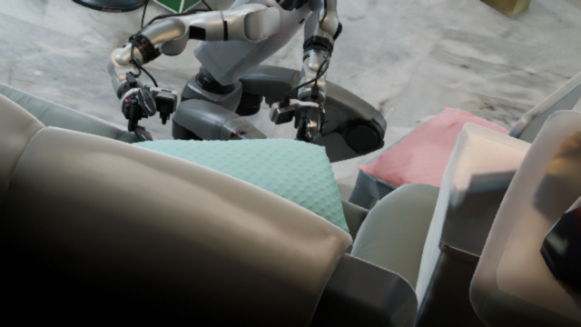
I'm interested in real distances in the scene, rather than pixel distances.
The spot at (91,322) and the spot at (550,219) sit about 0.8 m from each other.
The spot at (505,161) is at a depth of 4.1 m.
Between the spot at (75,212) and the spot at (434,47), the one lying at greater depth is the spot at (434,47).
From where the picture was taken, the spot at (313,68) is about 4.7 m away.
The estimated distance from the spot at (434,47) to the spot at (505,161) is 2.1 m.
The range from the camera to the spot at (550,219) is 3.7 m.
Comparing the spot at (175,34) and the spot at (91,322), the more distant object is the spot at (175,34).
